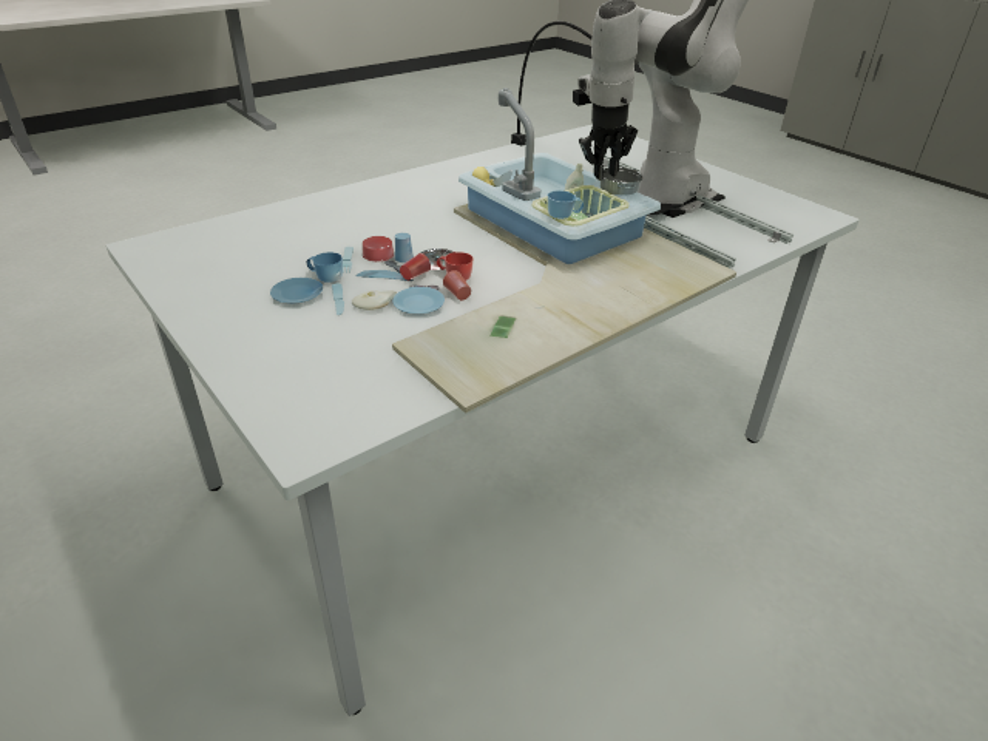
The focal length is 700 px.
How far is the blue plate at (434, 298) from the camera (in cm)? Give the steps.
Real size ≈ 10.0 cm
Edge pixels: (392, 300), (444, 300)
Size in the image = 444 - 392 = 52 px
Depth = focal length · real size / size in the image = 700 · 10.0 / 52 = 134.6 cm
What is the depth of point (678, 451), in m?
2.116
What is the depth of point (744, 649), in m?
1.594
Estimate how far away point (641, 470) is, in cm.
204.9
